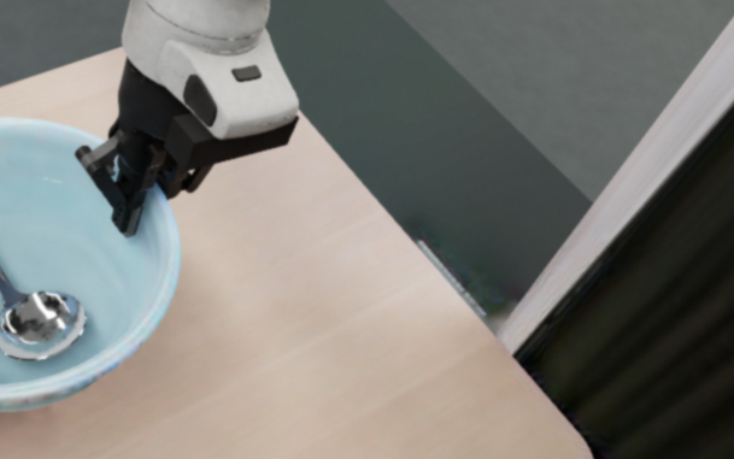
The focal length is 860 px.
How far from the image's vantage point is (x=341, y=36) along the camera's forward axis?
86.14 inches

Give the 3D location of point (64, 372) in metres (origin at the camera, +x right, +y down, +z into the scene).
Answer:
(-0.204, 0.096, 0.560)

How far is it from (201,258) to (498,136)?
1.354 metres

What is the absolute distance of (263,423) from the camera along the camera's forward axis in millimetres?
773

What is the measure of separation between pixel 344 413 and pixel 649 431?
29.0 centimetres

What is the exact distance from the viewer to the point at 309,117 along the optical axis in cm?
199.8

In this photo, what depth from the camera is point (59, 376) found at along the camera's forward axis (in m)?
0.557

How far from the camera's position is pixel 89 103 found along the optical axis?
948mm

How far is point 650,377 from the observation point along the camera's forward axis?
0.816 m

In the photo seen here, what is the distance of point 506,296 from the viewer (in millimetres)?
1829

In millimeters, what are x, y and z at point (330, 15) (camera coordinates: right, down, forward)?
(-98, -536, 2227)

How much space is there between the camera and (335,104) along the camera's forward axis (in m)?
2.044

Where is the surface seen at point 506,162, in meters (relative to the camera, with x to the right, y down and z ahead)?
(0.317, -0.152, 2.065)

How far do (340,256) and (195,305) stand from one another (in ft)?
0.544

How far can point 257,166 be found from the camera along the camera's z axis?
95.2 cm

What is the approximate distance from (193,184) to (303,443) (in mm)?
256
